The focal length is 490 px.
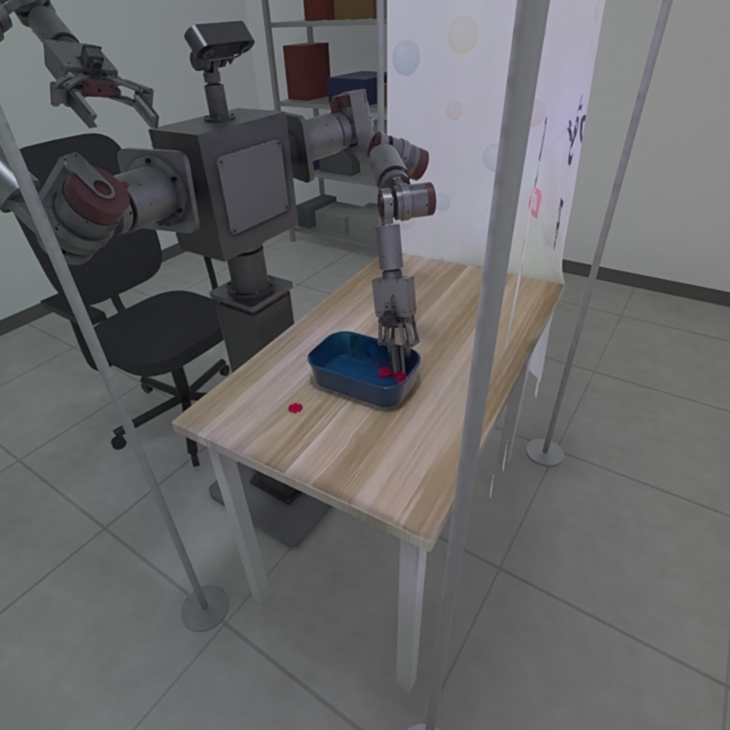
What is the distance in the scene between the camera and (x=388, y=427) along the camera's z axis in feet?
3.32

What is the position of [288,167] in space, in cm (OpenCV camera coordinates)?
(-19.3, -49.5, 123.6)

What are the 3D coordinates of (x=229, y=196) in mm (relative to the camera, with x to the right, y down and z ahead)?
(-305, -377, 1101)

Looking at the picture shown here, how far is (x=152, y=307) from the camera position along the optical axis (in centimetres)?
198.9

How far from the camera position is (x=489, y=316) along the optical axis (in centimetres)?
43.7

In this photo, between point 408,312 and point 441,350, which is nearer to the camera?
point 408,312

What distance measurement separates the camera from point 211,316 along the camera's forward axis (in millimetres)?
1918

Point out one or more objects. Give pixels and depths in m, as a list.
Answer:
- dark blue storage box (350, 364): 1.185 m

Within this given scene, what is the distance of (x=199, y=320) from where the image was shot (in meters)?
1.90

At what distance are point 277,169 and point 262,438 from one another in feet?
2.17

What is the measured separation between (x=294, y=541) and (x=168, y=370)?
731 millimetres

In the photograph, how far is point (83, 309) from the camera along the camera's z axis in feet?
2.81

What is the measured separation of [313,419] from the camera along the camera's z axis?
40.87 inches

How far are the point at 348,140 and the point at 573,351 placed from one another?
97.2cm

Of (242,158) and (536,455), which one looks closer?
(242,158)

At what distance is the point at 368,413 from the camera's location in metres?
1.05

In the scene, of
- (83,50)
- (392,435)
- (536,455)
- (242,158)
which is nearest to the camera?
(83,50)

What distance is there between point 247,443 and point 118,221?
47.0cm
